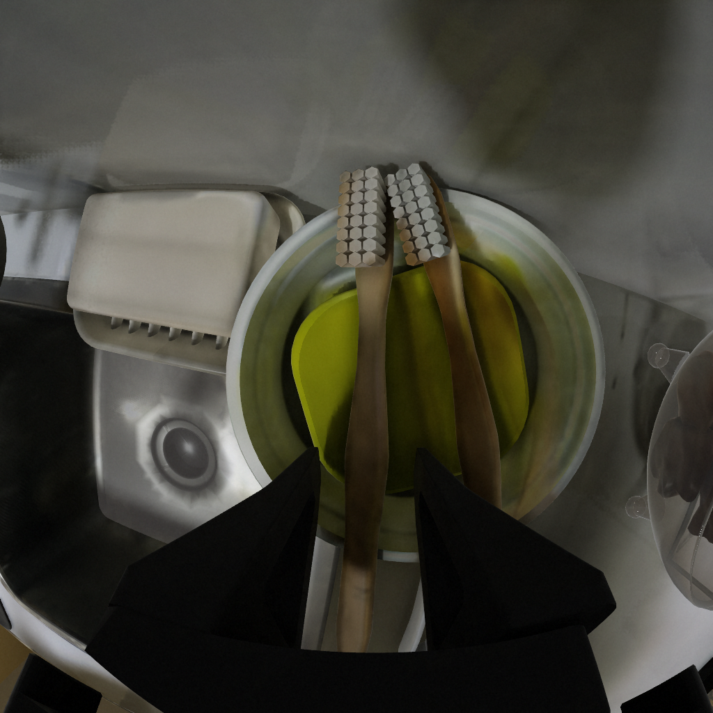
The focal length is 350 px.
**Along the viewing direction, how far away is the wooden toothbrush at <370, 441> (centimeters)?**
The wooden toothbrush at <370, 441> sits 9.9cm from the camera.

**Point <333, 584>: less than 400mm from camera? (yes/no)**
yes

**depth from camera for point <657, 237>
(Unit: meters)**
The distance from the camera to point <657, 237> is 0.087m.

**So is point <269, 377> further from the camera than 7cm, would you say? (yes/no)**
yes

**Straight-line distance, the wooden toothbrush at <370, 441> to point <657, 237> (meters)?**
Measured point to point, the wooden toothbrush at <370, 441> and point <657, 237> are 0.122m apart.

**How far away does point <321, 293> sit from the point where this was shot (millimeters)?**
Point <321, 293> appears at a camera distance of 139mm.

